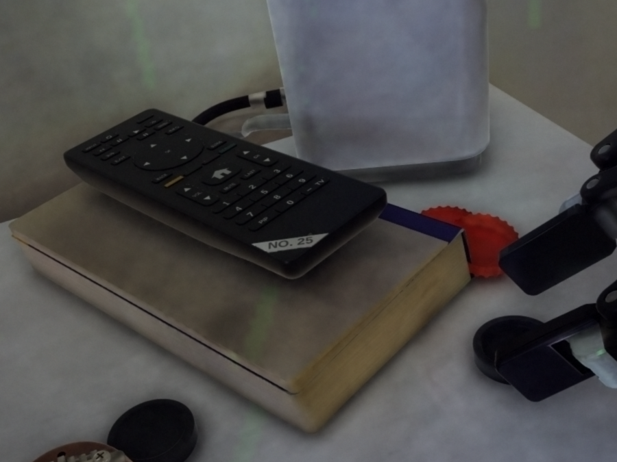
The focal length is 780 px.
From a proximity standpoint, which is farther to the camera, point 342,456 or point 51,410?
point 51,410

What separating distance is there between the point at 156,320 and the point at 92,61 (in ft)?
0.66

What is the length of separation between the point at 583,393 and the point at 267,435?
0.11 meters

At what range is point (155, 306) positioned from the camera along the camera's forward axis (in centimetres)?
30.3

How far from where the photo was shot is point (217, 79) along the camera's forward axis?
0.47m

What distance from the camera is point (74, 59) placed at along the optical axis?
443mm

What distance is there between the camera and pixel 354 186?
0.31 meters

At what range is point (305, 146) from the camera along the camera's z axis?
0.40 m

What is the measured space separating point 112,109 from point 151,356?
7.72 inches

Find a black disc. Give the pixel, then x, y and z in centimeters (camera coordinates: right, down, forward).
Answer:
[164, 442], at (-5.0, 7.4, 27.3)

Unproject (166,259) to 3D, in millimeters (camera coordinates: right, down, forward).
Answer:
(-60, 12, 328)

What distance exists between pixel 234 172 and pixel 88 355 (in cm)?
9.9

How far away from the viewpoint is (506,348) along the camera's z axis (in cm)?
24.5

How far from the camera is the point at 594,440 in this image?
25.5 cm

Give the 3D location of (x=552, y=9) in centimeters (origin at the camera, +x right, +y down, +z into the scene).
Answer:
(16.4, -14.9, 52.0)

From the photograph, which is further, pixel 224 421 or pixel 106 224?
pixel 106 224

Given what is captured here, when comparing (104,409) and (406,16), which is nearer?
(104,409)

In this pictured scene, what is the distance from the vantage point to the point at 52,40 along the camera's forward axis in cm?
43.4

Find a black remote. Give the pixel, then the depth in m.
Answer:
(134, 155), 0.358 m
